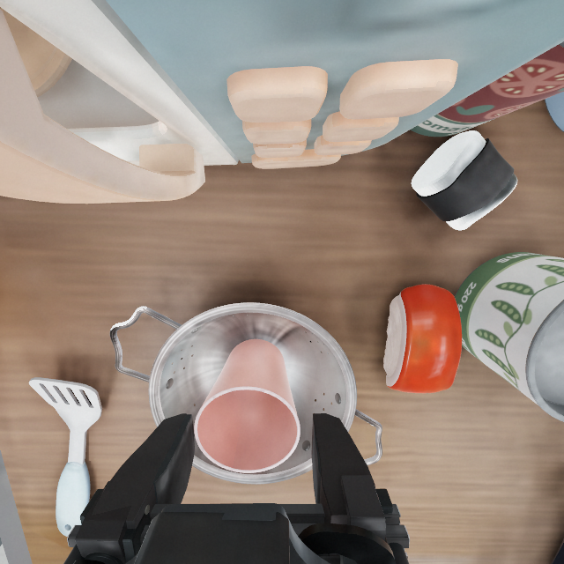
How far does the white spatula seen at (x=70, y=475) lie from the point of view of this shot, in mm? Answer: 181 mm
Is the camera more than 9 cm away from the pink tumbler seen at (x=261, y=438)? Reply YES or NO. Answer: YES
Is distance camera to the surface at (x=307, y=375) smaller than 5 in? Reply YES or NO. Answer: NO
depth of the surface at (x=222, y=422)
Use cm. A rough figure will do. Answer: 14 cm
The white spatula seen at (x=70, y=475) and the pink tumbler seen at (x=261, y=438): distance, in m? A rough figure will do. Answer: 0.14 m
